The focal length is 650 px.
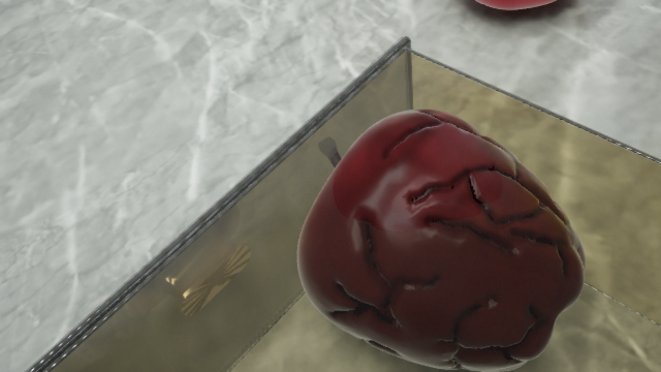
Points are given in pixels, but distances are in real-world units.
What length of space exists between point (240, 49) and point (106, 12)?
7.9 cm

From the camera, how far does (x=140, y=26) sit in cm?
30.8

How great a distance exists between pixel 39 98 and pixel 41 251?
84mm

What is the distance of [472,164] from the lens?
150 millimetres

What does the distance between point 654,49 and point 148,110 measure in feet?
0.668

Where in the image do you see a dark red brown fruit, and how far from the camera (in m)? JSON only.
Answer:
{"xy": [417, 182], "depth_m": 0.146}

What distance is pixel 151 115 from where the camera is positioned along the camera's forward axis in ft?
0.881

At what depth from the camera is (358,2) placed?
29.9cm

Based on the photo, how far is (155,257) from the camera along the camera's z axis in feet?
0.481

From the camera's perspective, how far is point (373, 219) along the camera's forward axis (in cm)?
14.6

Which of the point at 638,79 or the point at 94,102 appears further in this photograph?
the point at 94,102

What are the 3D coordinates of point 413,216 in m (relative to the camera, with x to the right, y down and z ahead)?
(0.018, 0.007, 0.144)

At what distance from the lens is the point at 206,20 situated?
0.305 m

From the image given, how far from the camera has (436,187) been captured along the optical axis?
0.146m

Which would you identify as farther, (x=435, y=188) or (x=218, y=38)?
(x=218, y=38)

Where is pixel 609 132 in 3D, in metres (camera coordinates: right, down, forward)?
(0.099, -0.019, 0.233)

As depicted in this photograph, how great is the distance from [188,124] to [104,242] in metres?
0.059
